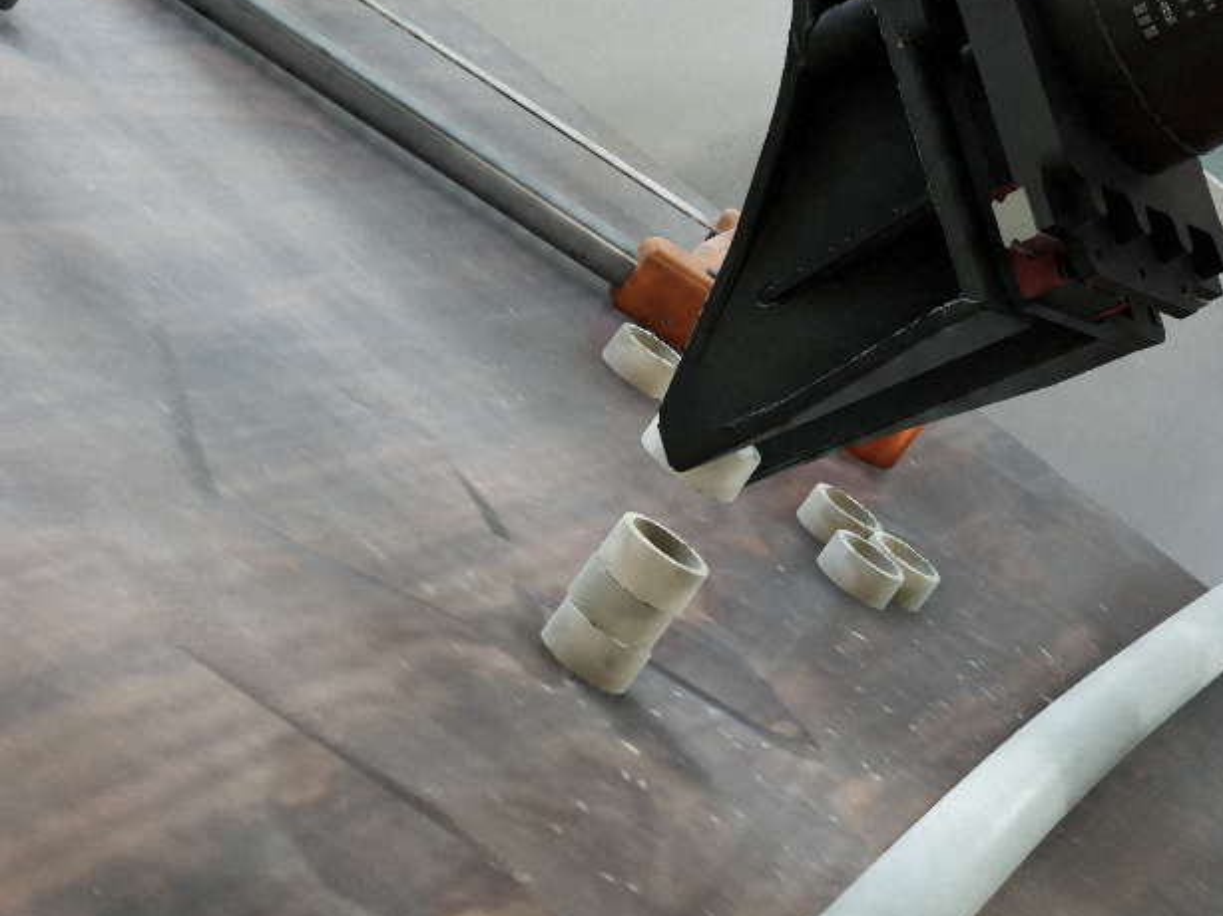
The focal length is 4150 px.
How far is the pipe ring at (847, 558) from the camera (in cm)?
103.8
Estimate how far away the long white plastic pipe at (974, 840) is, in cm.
87.8
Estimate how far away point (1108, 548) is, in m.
1.312
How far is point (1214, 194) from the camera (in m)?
1.765
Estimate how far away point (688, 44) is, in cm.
173.8
